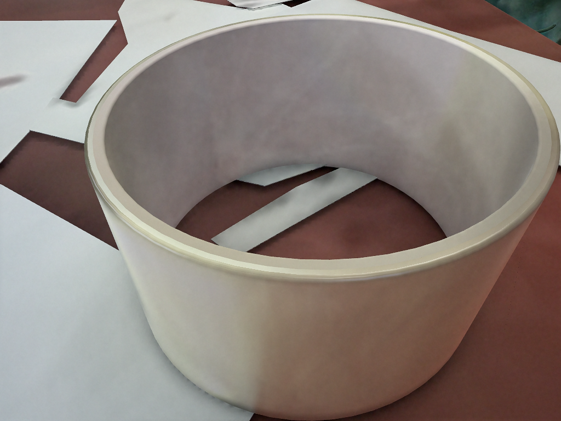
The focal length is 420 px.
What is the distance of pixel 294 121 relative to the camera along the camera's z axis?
132 millimetres

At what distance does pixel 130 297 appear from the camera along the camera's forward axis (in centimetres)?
11.1

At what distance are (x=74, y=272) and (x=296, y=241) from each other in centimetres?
6.3

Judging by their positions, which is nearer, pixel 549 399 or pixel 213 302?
pixel 213 302

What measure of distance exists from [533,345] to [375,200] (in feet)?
0.19

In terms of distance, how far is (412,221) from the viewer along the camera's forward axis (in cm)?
12.8

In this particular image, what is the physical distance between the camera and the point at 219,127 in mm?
124

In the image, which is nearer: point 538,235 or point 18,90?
point 538,235

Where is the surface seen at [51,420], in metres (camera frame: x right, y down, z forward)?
(-0.049, 0.045, 0.090)

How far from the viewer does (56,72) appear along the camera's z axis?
200 mm

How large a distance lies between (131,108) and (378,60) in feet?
0.22

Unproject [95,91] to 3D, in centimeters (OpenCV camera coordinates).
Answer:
(-8.2, -5.2, 18.5)

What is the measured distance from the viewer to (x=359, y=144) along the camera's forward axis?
0.13 m

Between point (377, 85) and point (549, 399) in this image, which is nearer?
point (549, 399)

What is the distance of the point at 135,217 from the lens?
0.06 meters

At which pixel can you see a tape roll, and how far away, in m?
(262,96), 0.124 m

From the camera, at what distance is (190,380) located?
0.09 meters

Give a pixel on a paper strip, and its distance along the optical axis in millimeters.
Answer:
[321,187], 137 millimeters

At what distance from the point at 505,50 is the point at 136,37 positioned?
7.24 inches
